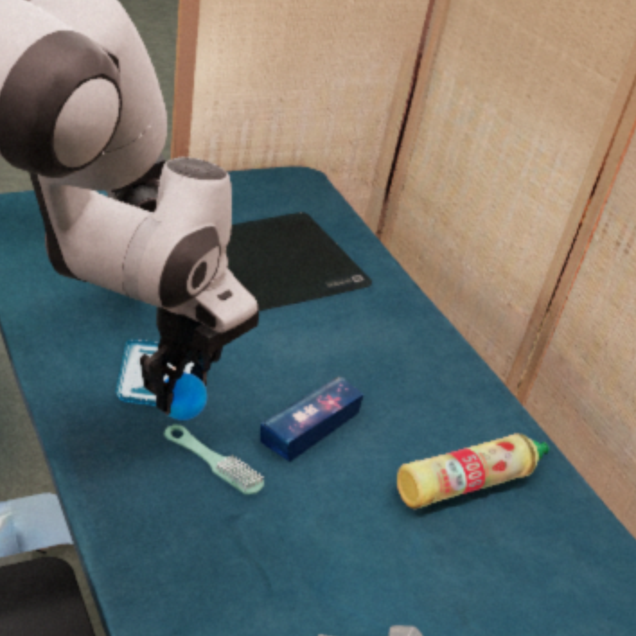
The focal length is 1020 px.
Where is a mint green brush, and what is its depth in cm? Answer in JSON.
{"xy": [248, 482], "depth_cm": 134.9}
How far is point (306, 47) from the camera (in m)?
1.885
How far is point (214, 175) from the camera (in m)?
1.124
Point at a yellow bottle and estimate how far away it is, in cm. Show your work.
Position in the image: (414, 477)
Edges: (398, 489), (536, 452)
Size in pixels = sqrt((536 - 398)**2 + (489 - 452)**2) = 143 px
True size ~ 20.0 cm
Distance = focal length * true size / size in pixels = 1020 * 20.0 / 143 = 142.7 cm
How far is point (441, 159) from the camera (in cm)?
203.6
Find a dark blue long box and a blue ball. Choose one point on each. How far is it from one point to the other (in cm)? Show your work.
Dark blue long box: pixel (338, 408), depth ~ 143.2 cm
Blue ball: pixel (193, 396), depth ~ 132.5 cm
Offset across the image ~ 19.5 cm
Depth offset = 143.2 - 132.5 = 10.7 cm
Straight-line distance = sqrt(offset across the image**2 + depth offset**2) = sqrt(19.5**2 + 10.7**2) = 22.2 cm
